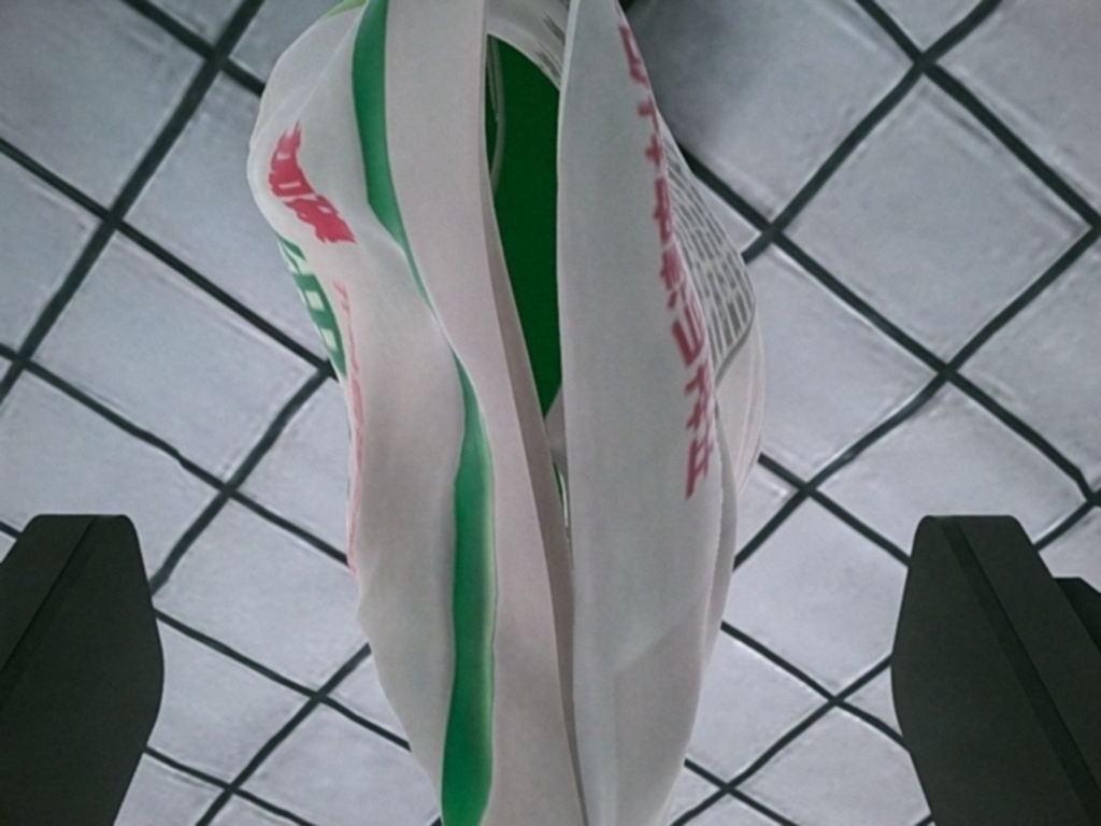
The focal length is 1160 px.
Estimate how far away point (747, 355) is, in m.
0.135
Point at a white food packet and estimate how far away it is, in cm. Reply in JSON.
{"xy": [447, 305], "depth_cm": 8.4}
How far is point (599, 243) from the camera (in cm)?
7.7
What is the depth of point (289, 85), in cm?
13.0
